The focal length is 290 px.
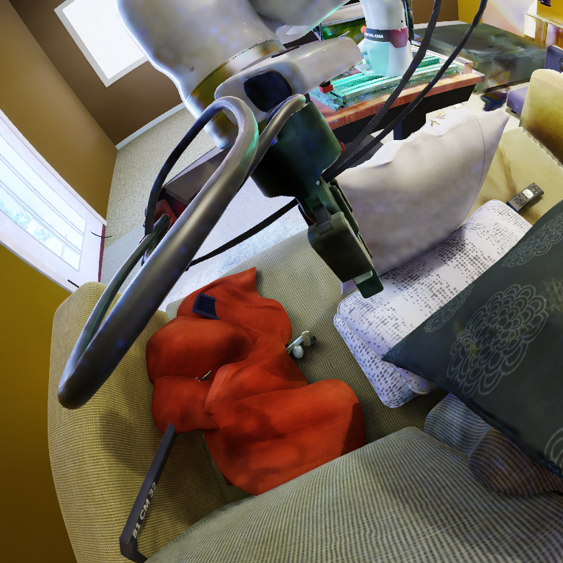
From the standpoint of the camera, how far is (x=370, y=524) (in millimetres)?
215

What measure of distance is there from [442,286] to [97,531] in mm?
760

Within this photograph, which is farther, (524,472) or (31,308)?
(31,308)

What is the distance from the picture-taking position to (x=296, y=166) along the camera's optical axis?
0.186 meters

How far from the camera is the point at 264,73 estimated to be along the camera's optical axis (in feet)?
0.405

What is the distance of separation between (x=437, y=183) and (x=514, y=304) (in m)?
0.260

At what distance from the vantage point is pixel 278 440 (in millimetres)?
486

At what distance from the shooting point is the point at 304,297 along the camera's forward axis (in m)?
0.750

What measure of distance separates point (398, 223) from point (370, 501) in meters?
0.403

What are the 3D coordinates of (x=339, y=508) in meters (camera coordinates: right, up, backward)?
(0.069, -0.273, -0.265)

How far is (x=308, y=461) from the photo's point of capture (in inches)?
18.80

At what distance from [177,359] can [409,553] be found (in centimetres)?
56.6

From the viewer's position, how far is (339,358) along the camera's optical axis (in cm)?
65.4

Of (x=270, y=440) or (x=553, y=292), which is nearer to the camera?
(x=553, y=292)

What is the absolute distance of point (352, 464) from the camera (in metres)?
0.380

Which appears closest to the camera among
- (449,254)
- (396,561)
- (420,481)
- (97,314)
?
(97,314)

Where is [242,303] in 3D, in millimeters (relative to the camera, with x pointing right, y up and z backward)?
(-102, -56, -740)
